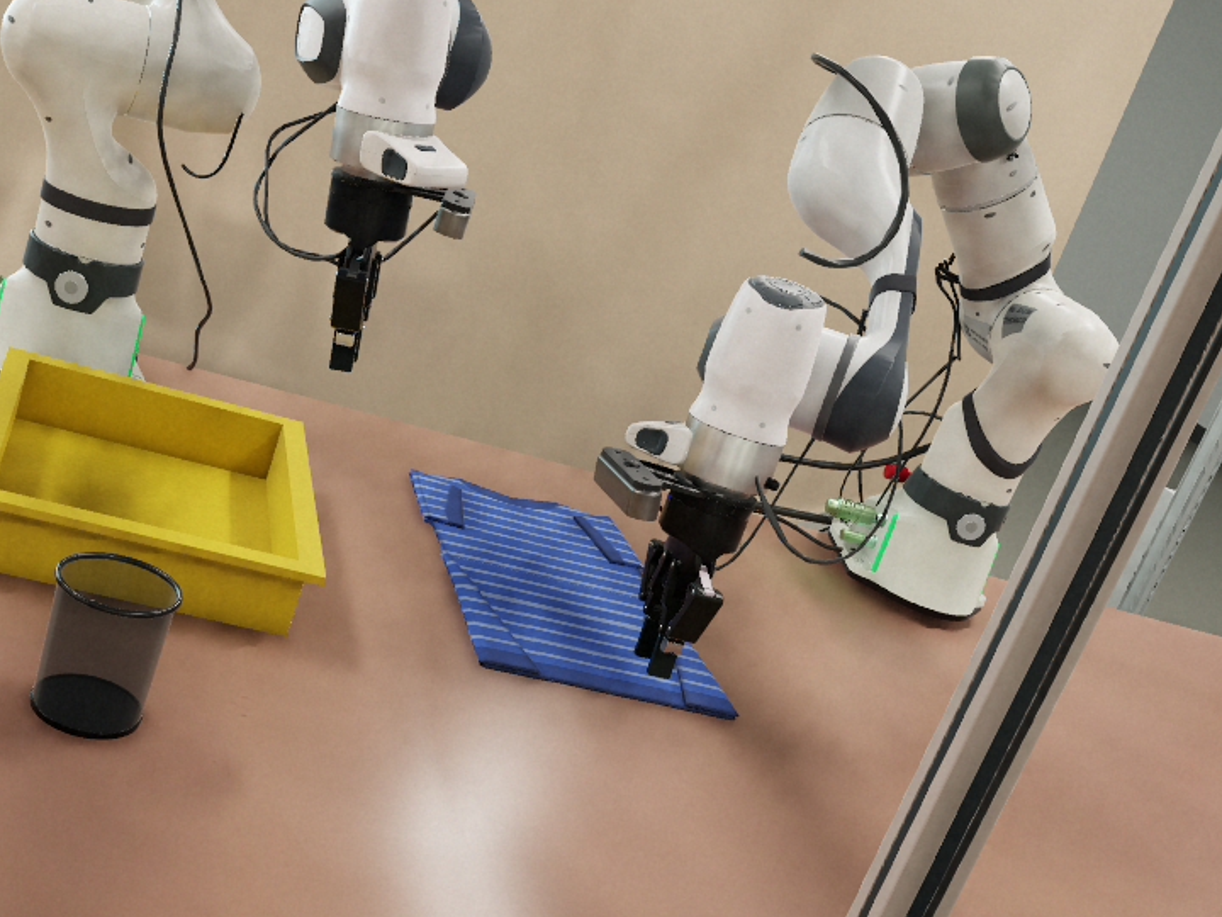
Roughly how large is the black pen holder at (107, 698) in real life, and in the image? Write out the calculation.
True span ≈ 13.3 cm
Edge pixels: (88, 738), (124, 555)
Span in the image = √((124 − 88)² + (738 − 555)²) = 187 px
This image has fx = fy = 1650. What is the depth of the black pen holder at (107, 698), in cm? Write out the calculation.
Depth = focal length × true span ÷ span in the image = 1650 × 13.3 ÷ 187 = 117.4 cm
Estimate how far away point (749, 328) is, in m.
1.39
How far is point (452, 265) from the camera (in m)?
2.69
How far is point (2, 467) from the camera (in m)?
1.50
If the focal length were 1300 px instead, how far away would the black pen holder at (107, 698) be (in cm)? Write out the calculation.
Depth = focal length × true span ÷ span in the image = 1300 × 13.3 ÷ 187 = 92.5 cm
